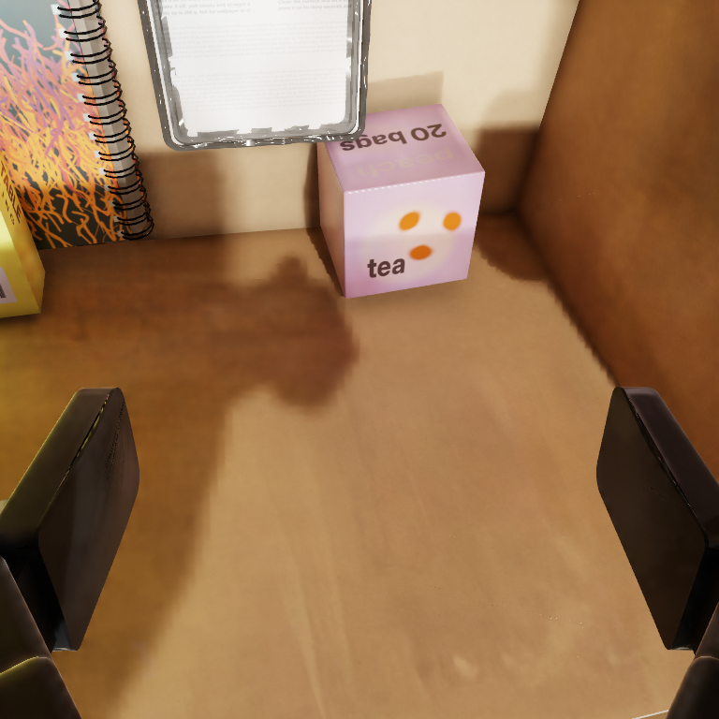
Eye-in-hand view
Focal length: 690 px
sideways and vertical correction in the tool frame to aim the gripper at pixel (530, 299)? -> right 8.6 cm / down 7.7 cm
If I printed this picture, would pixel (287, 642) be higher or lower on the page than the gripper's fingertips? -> lower
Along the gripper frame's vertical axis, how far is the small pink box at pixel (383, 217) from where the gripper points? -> down 2.4 cm
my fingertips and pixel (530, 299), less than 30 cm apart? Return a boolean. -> true
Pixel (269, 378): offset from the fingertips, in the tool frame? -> left 4.0 cm / down 8.6 cm / forward 14.5 cm
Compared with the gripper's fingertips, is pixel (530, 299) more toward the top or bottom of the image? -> top
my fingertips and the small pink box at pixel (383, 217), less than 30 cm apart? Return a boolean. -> true
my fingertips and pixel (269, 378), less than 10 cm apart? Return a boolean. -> false
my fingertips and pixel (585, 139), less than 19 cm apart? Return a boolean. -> false
